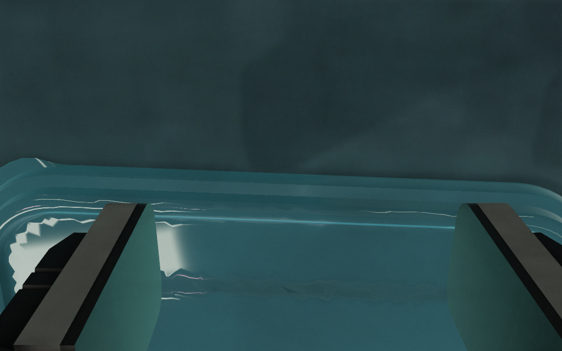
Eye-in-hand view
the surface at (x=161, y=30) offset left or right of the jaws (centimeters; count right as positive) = -3
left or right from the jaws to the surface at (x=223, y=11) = left
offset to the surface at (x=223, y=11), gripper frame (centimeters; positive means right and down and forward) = (-2, -4, 4)
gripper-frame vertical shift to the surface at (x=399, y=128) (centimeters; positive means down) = -1
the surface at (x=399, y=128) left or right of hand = right
